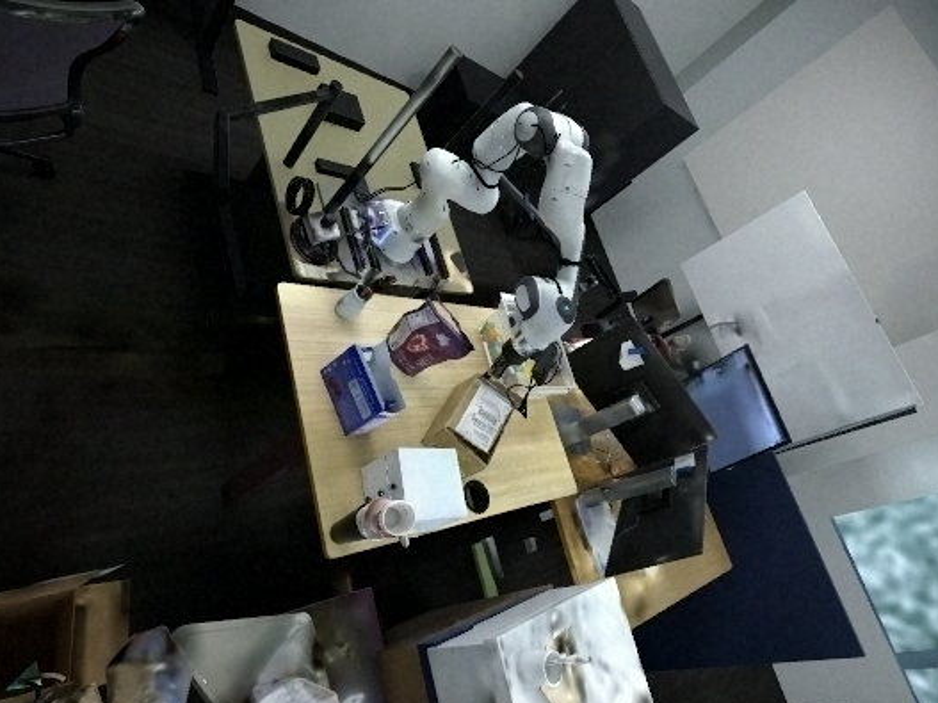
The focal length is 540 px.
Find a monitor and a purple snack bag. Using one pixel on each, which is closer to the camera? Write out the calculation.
Monitor: at (655, 395), depth ~ 189.8 cm
Purple snack bag: at (415, 347), depth ~ 145.0 cm
Compare the depths: 145.0 < 189.8
Closer: purple snack bag
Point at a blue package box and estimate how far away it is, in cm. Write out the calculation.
Position in the image: (355, 367)
Edges: (349, 347), (379, 425)
Apparent size = sqrt((379 - 349)**2 + (425 - 347)**2) = 84 px
Actual size ~ 19.2 cm
Distance = focal length * actual size / apparent size = 540 * 19.2 / 84 = 123.4 cm
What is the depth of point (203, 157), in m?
2.397
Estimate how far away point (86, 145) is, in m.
2.062
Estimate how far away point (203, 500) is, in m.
1.819
